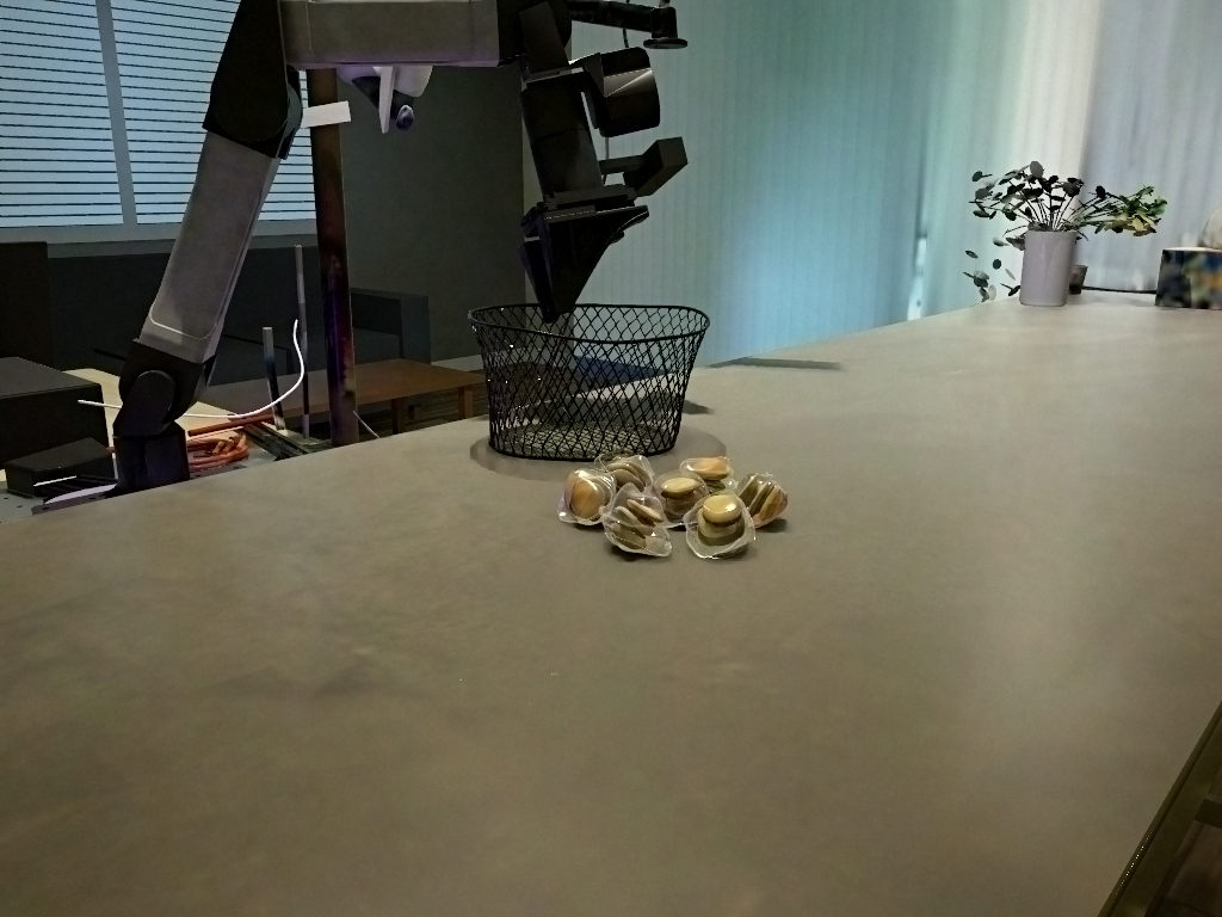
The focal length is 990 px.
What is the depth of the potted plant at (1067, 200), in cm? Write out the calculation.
Actual size ≈ 32.3 cm
Edges: (975, 196), (1164, 206)
Size in pixels = √((1164 − 975)² + (206 − 196)²) = 189 px
Depth = focal length × actual size / size in pixels = 990 × 32.3 / 189 = 169.2 cm
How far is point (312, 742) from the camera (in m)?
0.39
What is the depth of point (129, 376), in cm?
87.3
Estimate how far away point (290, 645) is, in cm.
46.9
